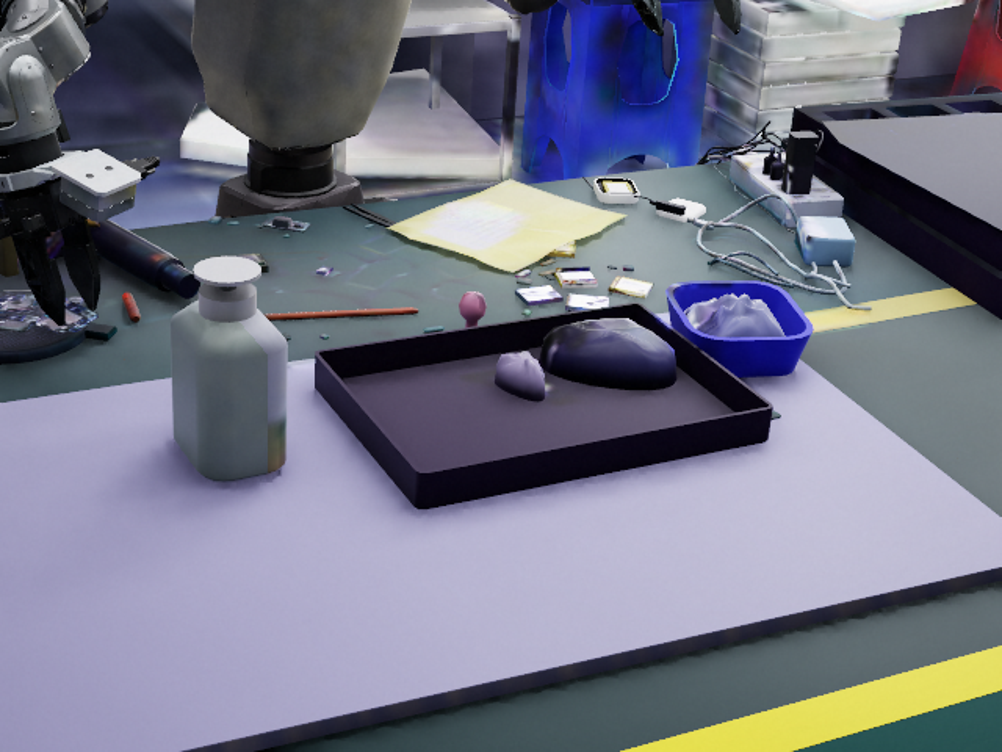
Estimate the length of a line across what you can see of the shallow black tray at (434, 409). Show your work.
True size ~ 29.5 cm
Edges: (352, 432), (733, 374)
Size in pixels = sqrt((733 - 352)**2 + (432 - 374)**2) = 385 px
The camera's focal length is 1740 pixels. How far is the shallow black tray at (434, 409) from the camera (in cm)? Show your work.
Distance = focal length * true size / size in pixels = 1740 * 29.5 / 385 = 133.3 cm
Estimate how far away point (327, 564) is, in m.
1.077
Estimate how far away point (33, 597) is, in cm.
102.6
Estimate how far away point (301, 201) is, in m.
1.738
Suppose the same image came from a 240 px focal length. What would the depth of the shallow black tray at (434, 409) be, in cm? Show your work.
Distance = focal length * true size / size in pixels = 240 * 29.5 / 385 = 18.4 cm
